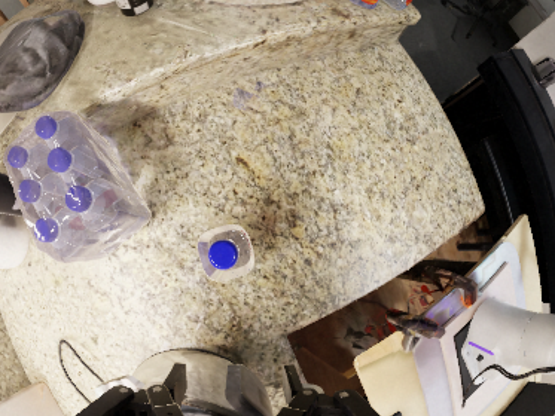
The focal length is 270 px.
Q: Estimate how far from the lens the spot at pixel x=341, y=144 is.
A: approximately 486 mm
Q: Estimate how far from the lens the spot at pixel x=215, y=323 is.
A: approximately 413 mm
Q: Estimate how far from the lens the spot at pixel x=265, y=320 is.
A: approximately 425 mm
Q: Estimate how far from the lens the spot at pixel x=61, y=324 is.
A: approximately 364 mm
Q: Estimate how far from the lens the spot at pixel x=354, y=164 is.
A: approximately 484 mm
Q: Estimate how far from the lens the spot at pixel x=176, y=335 is.
A: approximately 400 mm
